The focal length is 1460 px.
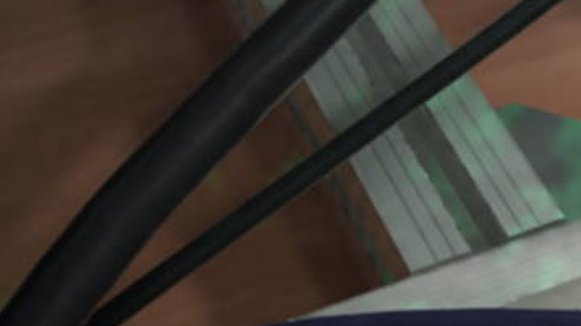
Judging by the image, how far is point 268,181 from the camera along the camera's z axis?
0.38 m

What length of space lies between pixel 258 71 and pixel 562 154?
0.07 metres

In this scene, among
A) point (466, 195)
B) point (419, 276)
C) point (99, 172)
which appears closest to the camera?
point (419, 276)

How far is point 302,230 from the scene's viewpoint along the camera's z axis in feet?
1.21

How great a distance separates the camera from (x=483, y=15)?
415mm

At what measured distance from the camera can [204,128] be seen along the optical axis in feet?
1.00

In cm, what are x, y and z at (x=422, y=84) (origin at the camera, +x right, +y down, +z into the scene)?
(2.9, -1.7, 31.4)

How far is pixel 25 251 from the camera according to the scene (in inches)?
14.57

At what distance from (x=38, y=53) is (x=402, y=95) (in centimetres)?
14.3

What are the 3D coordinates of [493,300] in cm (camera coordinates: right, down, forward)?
(4.2, 2.9, 30.2)

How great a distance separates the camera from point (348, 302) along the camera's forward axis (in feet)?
1.00

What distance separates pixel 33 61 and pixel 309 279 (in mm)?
113

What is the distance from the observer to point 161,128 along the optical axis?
0.31m

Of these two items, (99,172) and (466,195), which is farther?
(99,172)

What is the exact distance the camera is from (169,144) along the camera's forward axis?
0.30m

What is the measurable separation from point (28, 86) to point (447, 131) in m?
0.13

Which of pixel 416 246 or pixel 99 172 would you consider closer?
pixel 416 246
